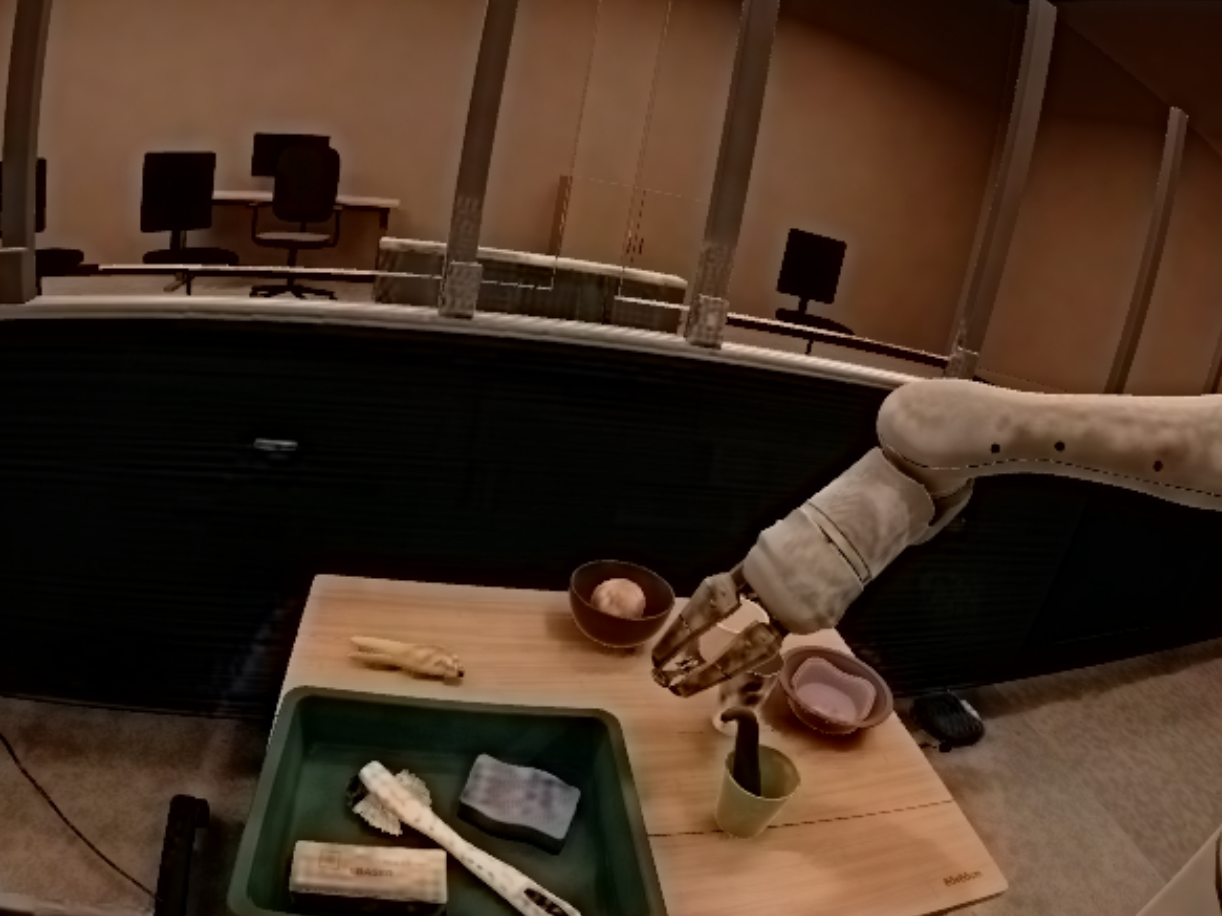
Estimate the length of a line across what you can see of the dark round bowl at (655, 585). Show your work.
Physical size ≈ 13.3 cm
Edges: (568, 595), (670, 612)
Size in pixels = √((670 − 568)² + (612 − 595)²) = 103 px
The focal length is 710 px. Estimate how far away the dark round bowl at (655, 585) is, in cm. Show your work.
Distance from the camera = focal length × physical size / size in pixels = 710 × 13.3 / 103 = 91.7 cm
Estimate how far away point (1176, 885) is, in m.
0.147
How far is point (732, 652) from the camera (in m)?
0.522
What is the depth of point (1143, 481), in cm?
39.1
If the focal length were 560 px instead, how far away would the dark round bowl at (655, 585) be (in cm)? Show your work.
Distance from the camera = focal length × physical size / size in pixels = 560 × 13.3 / 103 = 72.3 cm
